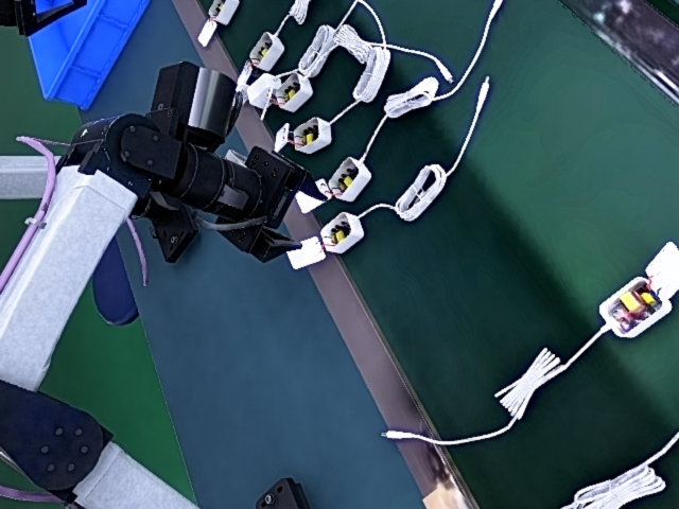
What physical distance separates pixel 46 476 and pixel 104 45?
43.12 inches

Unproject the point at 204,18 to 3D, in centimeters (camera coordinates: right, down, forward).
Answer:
(-23.7, -41.4, 116.7)

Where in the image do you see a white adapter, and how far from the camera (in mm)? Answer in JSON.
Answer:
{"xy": [632, 314], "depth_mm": 586}

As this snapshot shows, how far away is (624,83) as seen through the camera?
2.068 ft

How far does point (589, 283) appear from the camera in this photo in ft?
2.045

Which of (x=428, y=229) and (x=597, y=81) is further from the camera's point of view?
(x=428, y=229)

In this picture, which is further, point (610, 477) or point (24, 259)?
point (610, 477)

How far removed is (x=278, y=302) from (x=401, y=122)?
30.2 cm

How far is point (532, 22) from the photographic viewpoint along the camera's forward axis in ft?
2.335

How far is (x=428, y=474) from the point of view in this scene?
0.701m

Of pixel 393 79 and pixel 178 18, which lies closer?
pixel 393 79

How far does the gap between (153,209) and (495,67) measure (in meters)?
0.597

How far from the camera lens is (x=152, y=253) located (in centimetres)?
118.7

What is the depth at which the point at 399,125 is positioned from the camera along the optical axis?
821mm

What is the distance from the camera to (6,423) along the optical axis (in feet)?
1.608

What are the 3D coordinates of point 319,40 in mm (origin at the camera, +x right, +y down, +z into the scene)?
(-28, -301, 936)

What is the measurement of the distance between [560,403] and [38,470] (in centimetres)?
45.3

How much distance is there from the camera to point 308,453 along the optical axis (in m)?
0.843
